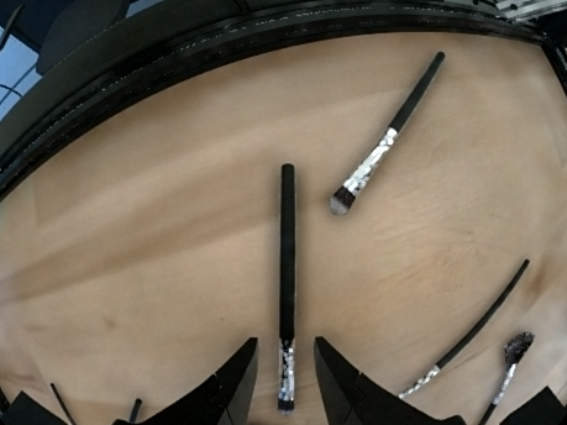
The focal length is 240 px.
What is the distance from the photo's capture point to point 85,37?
0.492 metres

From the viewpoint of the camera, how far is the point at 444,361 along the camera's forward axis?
108 mm

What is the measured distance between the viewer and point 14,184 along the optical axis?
10.8 cm

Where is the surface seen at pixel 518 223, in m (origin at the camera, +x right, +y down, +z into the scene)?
(0.168, 0.009, 0.117)

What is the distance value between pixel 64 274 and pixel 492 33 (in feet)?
1.283

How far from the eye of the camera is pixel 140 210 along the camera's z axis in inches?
4.51

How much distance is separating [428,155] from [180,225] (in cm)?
13.8

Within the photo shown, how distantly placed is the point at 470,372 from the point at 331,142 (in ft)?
0.617

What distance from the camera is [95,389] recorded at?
109mm

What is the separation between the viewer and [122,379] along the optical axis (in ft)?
0.361

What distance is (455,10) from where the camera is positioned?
0.351 feet

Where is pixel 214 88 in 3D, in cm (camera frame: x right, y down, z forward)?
(-3.8, -6.8, 11.7)

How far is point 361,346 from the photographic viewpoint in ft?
0.371

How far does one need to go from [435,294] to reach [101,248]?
19.3 centimetres
